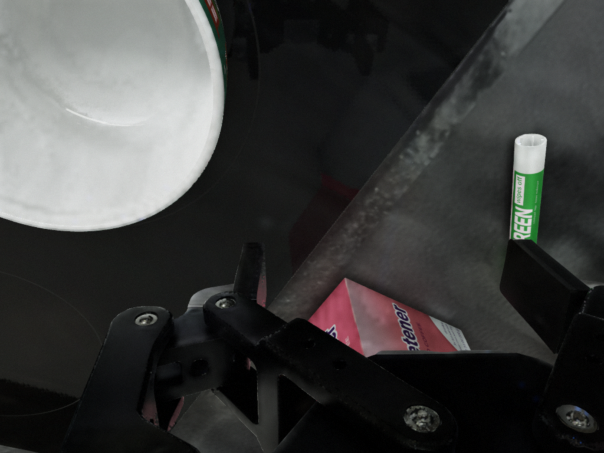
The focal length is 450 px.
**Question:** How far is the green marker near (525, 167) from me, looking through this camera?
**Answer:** 281 millimeters

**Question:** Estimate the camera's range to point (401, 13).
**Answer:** 233 millimeters

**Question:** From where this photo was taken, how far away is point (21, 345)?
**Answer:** 344 millimeters

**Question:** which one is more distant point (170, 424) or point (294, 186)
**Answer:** Point (294, 186)

